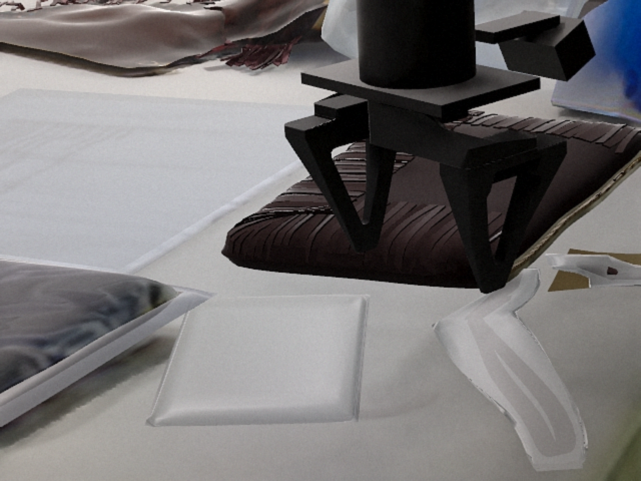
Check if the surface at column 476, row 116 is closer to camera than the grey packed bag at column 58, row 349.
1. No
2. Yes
1. No
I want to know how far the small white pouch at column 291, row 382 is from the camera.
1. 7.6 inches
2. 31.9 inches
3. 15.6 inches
2. 31.9 inches
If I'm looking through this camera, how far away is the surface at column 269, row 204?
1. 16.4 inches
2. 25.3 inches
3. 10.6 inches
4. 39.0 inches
4. 39.0 inches
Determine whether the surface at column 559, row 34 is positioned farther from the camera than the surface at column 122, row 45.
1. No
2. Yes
1. No
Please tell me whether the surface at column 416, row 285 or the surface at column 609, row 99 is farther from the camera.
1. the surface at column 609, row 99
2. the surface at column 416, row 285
1. the surface at column 609, row 99
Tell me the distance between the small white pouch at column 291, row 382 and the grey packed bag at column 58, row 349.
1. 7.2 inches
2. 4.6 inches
2. 4.6 inches
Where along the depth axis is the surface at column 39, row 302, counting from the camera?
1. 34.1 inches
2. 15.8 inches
1. 34.1 inches
